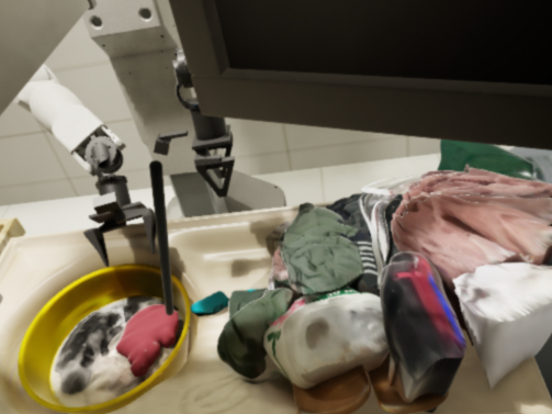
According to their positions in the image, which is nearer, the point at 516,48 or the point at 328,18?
the point at 516,48

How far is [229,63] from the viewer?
1.749 ft

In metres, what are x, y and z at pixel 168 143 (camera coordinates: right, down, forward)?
(-0.188, -0.111, 0.892)

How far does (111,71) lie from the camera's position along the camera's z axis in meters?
2.346

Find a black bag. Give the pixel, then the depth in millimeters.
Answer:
(428, 320), 615 millimeters

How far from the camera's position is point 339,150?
2615 millimetres

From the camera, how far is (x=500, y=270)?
0.696 meters

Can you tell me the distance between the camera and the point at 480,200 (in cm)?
76.8

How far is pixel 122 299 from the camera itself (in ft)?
3.695

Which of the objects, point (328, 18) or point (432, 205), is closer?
point (328, 18)

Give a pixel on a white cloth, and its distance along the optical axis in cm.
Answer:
(537, 302), 66.7 cm

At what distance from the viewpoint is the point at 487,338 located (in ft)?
2.218

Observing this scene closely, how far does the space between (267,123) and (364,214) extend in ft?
5.455

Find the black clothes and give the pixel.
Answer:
(70, 357)

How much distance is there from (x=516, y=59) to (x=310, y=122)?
7.49 inches

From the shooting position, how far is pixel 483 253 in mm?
716

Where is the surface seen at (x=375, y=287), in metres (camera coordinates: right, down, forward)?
(0.159, 0.128, 0.821)

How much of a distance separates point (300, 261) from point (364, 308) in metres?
0.146

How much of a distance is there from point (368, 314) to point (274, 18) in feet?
1.489

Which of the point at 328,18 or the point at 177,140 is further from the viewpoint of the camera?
the point at 177,140
